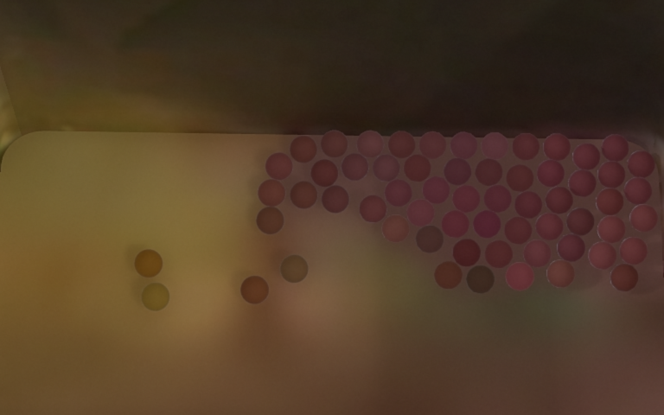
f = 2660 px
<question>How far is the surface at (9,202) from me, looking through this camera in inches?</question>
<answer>roughly 27.3 inches</answer>
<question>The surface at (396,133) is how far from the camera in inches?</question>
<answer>roughly 27.6 inches</answer>
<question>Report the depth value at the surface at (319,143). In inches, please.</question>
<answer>roughly 27.8 inches</answer>
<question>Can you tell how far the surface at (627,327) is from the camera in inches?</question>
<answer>roughly 26.8 inches</answer>
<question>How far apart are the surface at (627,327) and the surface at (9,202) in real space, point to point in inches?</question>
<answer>roughly 6.4 inches</answer>
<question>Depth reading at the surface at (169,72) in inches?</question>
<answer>roughly 26.8 inches</answer>
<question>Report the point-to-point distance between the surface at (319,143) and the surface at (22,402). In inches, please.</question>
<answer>roughly 4.2 inches</answer>
